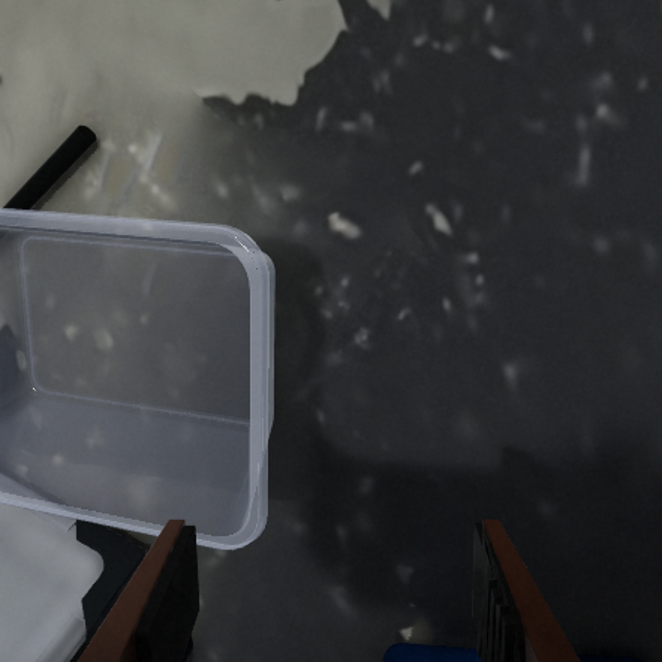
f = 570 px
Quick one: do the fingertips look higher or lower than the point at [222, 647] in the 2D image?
The fingertips are higher in the 2D image.
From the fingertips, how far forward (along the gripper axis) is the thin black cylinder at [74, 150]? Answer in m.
0.112 m more.
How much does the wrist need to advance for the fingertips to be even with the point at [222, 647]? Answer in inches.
Around 4.6 in to go.
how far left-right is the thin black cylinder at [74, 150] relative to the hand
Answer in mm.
I'd say 111 mm left.
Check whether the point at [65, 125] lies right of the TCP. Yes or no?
No
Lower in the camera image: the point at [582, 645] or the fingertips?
In the camera image, the point at [582, 645] appears lower than the fingertips.
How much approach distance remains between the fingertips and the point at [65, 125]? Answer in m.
0.122 m ahead.
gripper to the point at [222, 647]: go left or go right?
Easy: left.
